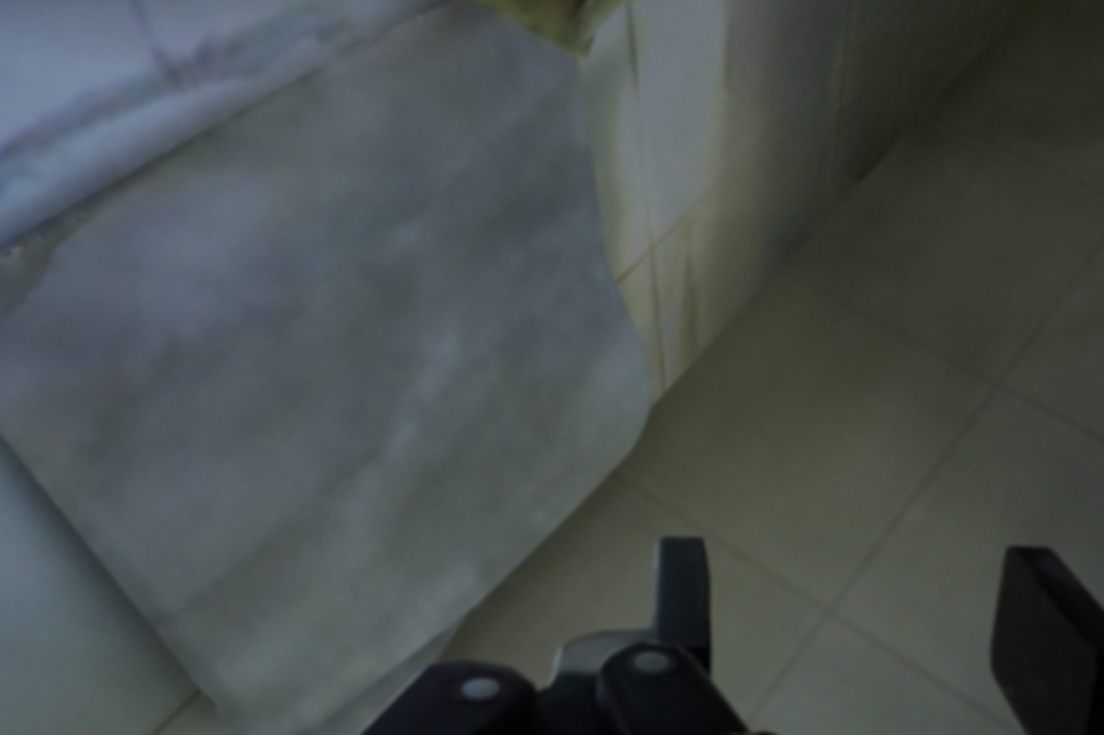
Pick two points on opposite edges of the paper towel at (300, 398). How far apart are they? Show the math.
True size ≈ 13.9 cm
Endpoints: (97, 557), (595, 168)
Size in pixels = sqrt((595 - 97)^2 + (557 - 168)^2) = 632 px
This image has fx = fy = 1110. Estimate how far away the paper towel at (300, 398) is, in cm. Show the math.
Distance from the camera = focal length * true size / size in pixels = 1110 * 13.9 / 632 = 24.4 cm
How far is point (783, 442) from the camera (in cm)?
38.4
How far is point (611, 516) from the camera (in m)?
0.370
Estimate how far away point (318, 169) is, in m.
0.207
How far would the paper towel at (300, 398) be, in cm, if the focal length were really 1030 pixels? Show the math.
Distance from the camera = focal length * true size / size in pixels = 1030 * 13.9 / 632 = 22.7 cm
